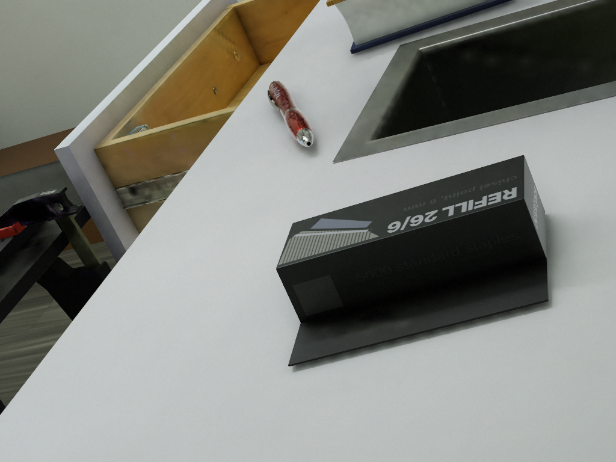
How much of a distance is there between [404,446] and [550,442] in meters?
0.053

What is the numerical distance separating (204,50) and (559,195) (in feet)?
2.867

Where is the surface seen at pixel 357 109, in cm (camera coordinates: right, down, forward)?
(3.1, -7.5, 69.9)

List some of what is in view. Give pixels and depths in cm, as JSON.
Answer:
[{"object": "red pen", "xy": [295, 119], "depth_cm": 68.6}]

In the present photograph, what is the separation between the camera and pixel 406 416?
1.340ft

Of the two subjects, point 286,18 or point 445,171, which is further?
point 286,18

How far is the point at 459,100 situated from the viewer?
75.7 cm

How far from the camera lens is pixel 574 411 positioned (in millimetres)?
374

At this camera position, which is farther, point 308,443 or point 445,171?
point 445,171

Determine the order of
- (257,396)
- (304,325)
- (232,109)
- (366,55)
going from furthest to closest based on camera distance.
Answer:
(232,109) > (366,55) > (304,325) > (257,396)

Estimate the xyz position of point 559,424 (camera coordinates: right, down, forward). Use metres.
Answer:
(0.082, 0.063, 0.371)

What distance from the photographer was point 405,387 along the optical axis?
0.424 m

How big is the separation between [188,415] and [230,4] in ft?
3.365

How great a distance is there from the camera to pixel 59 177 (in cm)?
124.4

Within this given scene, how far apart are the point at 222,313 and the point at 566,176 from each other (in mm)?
171

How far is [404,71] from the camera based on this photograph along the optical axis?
0.720m

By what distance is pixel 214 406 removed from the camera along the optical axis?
1.532 feet

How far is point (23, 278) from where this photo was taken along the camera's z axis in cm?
103.1
